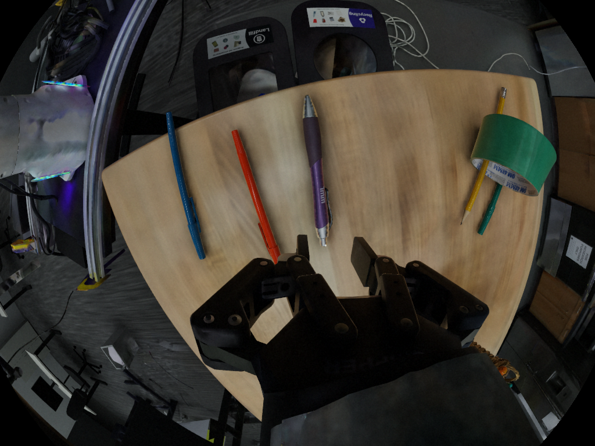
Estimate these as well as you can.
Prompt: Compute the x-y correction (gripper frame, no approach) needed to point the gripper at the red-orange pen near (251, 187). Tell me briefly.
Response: Shift 64 mm left and 37 mm up.

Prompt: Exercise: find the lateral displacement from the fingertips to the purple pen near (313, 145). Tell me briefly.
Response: 11 mm left, roughly.

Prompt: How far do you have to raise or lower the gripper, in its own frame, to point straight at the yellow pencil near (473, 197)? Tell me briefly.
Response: Nudge it 34 mm up.

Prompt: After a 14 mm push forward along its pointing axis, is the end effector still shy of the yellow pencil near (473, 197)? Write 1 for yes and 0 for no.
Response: 1

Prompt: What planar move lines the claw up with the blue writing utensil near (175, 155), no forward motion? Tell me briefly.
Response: The move is 137 mm left and 71 mm up.

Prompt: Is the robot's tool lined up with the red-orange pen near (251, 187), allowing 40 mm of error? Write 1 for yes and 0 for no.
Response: 0

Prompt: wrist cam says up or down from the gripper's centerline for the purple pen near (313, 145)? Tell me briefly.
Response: Move the hand up.

